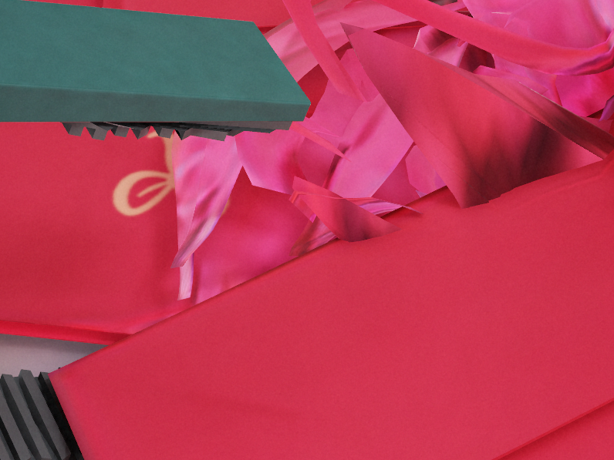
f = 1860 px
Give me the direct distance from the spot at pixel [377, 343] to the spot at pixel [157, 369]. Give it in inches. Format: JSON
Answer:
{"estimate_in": 1.7}
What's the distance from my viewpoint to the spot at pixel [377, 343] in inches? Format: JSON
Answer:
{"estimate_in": 13.8}
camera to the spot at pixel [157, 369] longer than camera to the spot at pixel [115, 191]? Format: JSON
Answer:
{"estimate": false}
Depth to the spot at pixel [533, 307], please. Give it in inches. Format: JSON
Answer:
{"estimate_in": 13.7}
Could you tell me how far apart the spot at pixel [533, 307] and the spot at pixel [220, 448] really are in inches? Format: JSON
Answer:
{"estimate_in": 2.5}
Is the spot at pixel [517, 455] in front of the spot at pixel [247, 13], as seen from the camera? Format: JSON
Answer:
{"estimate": true}
